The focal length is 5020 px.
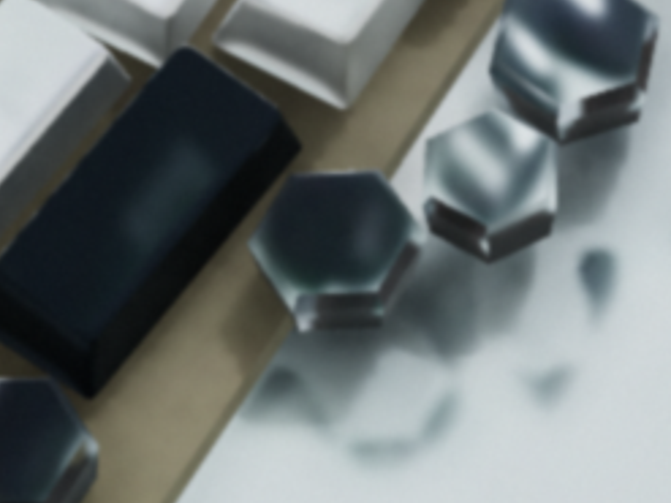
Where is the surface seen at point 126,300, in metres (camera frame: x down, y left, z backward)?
(0.005, 0.020, -0.488)

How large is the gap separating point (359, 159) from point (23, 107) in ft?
0.113

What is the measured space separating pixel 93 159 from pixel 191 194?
0.010 m

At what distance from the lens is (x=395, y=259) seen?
0.491 metres

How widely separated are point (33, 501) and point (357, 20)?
0.060 meters

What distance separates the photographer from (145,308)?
49.3cm

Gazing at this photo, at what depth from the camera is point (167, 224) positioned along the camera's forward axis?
0.492m

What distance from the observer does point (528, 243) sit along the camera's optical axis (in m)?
0.498

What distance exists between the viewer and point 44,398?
0.484 meters

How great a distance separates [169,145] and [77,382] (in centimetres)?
2.5

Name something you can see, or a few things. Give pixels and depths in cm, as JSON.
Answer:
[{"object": "black keycap", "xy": [131, 213], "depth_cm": 49.2}]

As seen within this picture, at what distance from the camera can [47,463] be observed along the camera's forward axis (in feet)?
1.578

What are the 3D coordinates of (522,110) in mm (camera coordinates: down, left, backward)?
(-14, -19, -504)

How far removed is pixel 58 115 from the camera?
50.0cm

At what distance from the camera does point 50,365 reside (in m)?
0.494
